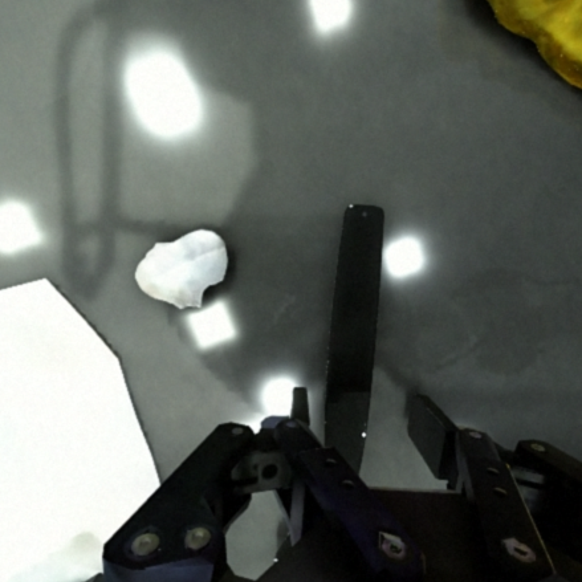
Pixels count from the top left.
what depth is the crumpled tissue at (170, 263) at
0.148 m.
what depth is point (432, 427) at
0.131 m.
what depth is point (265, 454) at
0.105 m.
